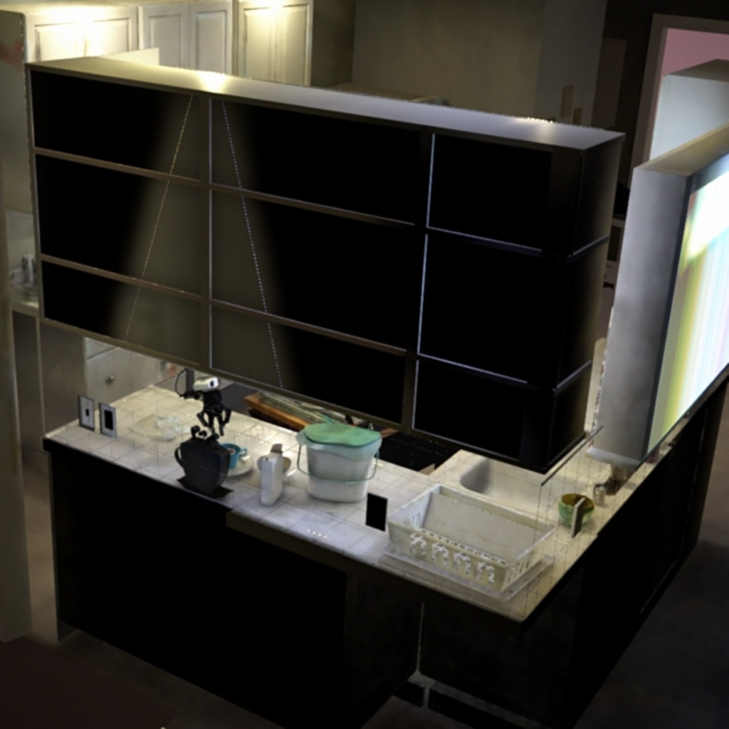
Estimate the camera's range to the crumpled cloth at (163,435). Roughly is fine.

Approximately 4.3 metres.

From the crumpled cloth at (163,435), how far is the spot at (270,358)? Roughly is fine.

Approximately 0.9 metres.

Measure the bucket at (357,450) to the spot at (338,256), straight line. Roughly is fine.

Approximately 0.8 metres.

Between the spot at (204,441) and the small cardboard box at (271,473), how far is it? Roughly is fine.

Approximately 0.3 metres.

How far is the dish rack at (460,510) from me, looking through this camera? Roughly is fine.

Approximately 3.7 metres.

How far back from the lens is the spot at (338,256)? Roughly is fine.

Approximately 3.3 metres.

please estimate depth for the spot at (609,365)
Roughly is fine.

Approximately 3.5 metres.

